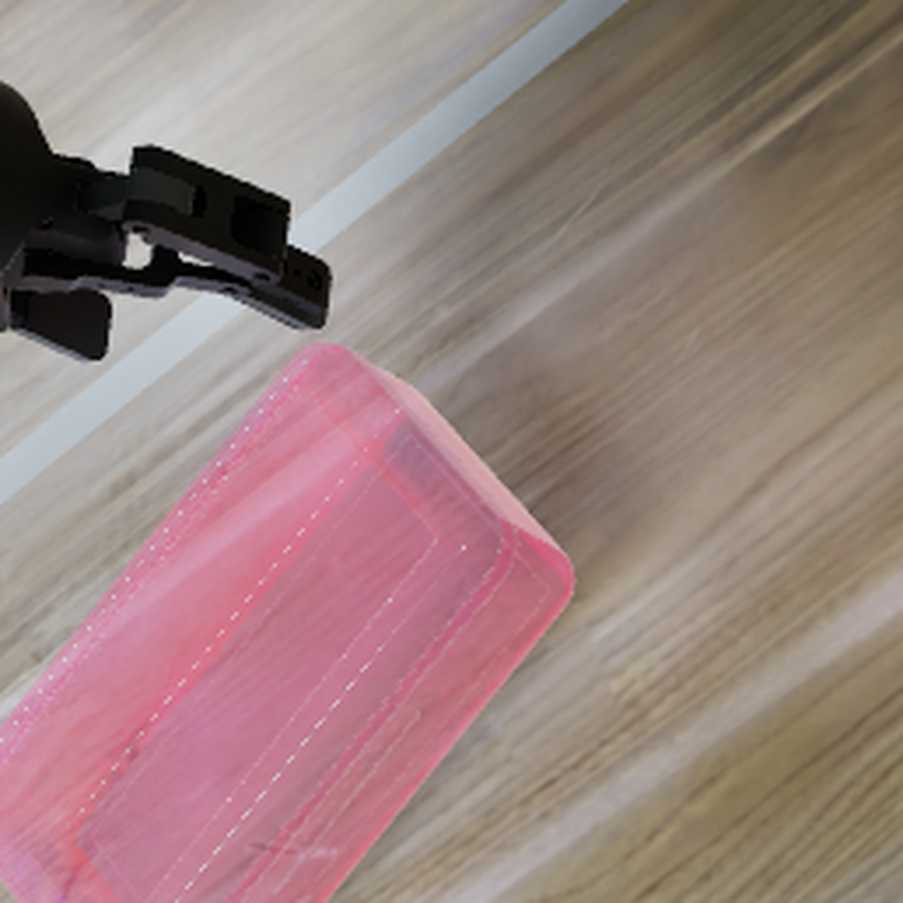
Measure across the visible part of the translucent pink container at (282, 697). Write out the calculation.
True size ≈ 12.3 cm
Edges: (123, 570), (409, 799)
Apparent size = √((409 − 123)² + (799 − 570)²) = 366 px
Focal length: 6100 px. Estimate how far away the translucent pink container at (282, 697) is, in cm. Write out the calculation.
Distance from the camera = focal length × true size / apparent size = 6100 × 12.3 / 366 = 205.0 cm
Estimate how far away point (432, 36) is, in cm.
205.0
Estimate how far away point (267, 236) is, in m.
1.82
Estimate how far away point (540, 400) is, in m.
1.96
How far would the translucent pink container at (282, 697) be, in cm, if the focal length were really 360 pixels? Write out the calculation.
Distance from the camera = focal length × true size / apparent size = 360 × 12.3 / 366 = 12.1 cm
